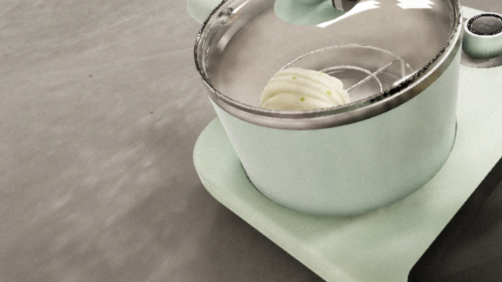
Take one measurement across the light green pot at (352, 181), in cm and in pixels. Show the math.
Actual size: about 13.3 cm
Opposite edges: (240, 159), (457, 97)
Size in the image = sqrt((457 - 240)^2 + (159 - 97)^2) = 226 px
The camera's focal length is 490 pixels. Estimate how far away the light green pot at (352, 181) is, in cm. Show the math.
Distance from the camera = focal length * actual size / size in the image = 490 * 13.3 / 226 = 28.8 cm
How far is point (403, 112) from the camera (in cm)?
24.8
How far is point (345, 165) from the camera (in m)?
0.27
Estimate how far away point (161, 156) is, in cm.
45.8
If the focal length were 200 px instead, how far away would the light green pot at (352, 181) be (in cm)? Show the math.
Distance from the camera = focal length * actual size / size in the image = 200 * 13.3 / 226 = 11.8 cm
